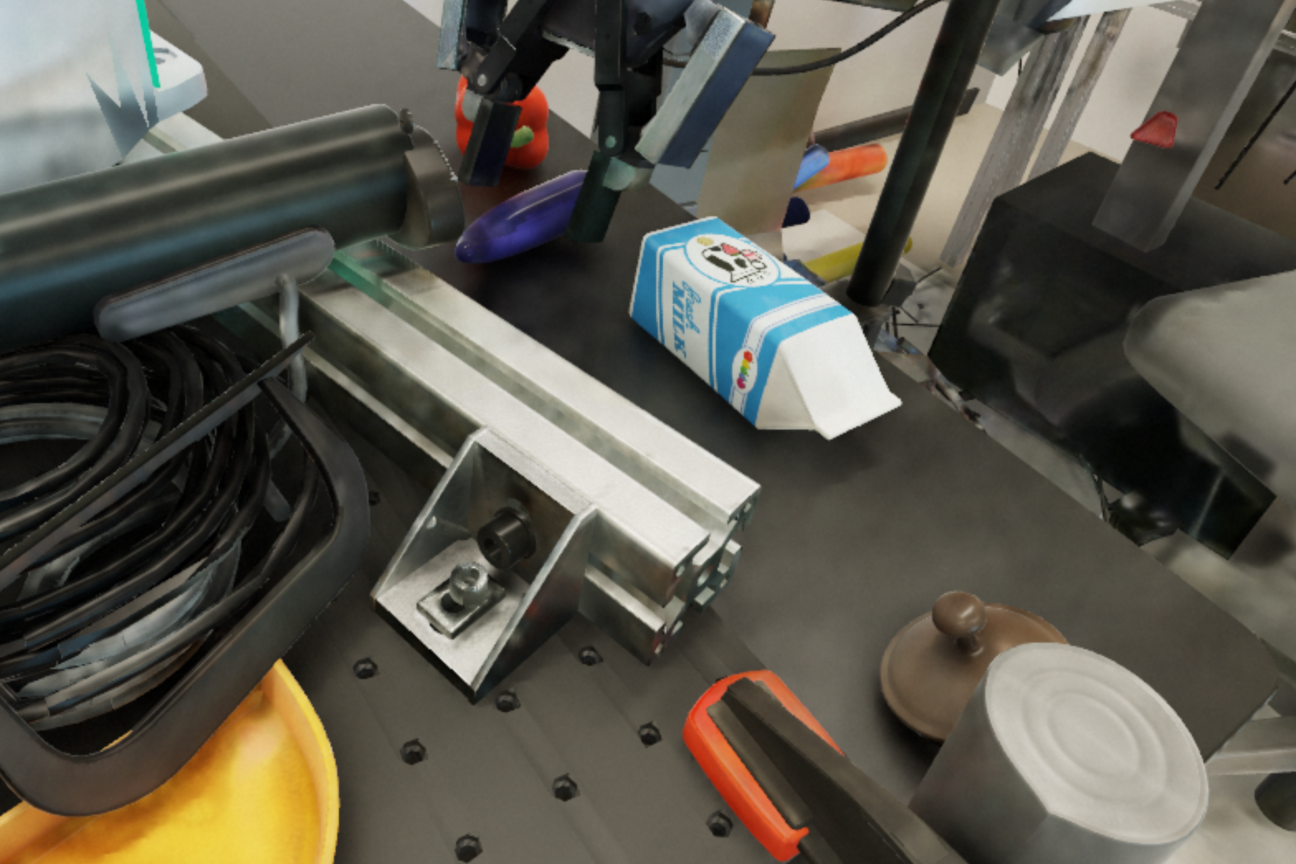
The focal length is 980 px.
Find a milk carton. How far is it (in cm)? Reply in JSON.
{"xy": [789, 365], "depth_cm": 33.0}
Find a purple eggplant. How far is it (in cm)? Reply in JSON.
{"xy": [546, 208], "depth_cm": 42.4}
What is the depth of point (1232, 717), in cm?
27.9
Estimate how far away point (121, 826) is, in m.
0.198
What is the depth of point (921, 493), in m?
0.339
